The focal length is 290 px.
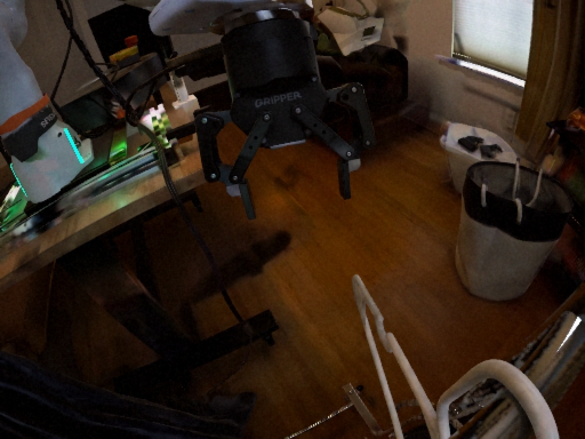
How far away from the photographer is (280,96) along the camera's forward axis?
22.1cm

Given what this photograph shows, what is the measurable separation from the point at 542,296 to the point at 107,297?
1.46 m

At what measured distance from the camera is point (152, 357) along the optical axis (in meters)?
0.96

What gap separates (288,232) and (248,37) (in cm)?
116.9

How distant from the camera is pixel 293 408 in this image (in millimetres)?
784

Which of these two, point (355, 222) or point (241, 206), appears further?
point (241, 206)

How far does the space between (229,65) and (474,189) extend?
861mm

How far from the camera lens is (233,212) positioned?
4.910 feet

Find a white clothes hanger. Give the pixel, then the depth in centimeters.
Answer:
(490, 368), 7.4 centimeters

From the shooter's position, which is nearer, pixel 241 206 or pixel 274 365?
pixel 274 365

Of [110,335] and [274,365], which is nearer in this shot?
[274,365]

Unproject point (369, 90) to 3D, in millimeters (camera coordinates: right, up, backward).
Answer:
(501, 835, -1744)

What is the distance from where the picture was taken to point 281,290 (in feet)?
3.66

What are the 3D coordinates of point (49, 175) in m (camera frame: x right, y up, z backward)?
(-0.435, 0.079, -0.397)

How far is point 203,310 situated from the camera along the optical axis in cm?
109.5

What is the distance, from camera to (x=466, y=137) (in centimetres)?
123.4

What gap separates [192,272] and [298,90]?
1169mm

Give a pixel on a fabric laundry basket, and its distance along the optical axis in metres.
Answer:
(490, 239), 0.798 metres

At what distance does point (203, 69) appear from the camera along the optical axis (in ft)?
0.90
